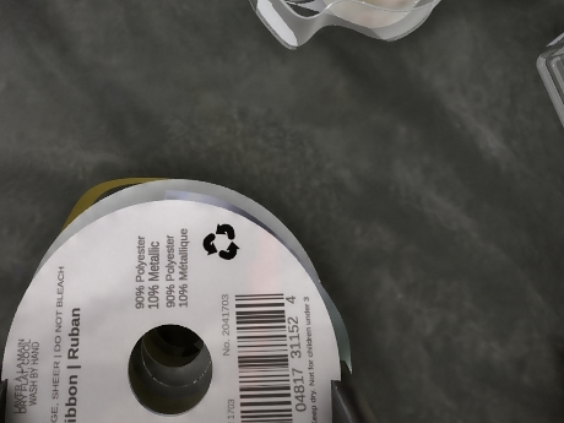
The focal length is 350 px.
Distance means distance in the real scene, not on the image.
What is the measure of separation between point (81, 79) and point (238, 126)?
70 millimetres

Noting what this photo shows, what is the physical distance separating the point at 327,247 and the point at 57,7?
157 millimetres

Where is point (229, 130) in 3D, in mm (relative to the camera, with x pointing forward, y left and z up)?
(136, 22, 33)

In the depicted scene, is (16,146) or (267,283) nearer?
(267,283)

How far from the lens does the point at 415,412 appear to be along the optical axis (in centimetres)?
14.0

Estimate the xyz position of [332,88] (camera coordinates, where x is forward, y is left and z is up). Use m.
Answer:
(0.144, -0.019, 0.051)

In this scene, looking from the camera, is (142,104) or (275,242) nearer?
(275,242)

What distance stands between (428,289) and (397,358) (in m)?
0.03

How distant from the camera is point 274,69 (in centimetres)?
14.5

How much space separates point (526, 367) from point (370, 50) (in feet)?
0.40

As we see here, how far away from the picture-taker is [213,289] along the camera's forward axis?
8.9cm

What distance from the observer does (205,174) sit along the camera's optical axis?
0.450 feet

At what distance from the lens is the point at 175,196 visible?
0.329 feet

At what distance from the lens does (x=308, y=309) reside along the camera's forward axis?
0.09 m

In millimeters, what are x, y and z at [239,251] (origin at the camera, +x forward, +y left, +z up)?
(90, 12, -10)

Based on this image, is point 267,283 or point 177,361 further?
point 177,361

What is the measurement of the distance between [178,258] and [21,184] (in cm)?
9.1

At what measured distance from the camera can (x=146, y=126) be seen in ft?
0.44

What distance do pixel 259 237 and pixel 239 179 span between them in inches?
2.09

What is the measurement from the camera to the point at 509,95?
0.525 feet

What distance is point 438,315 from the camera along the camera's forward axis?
5.82 inches
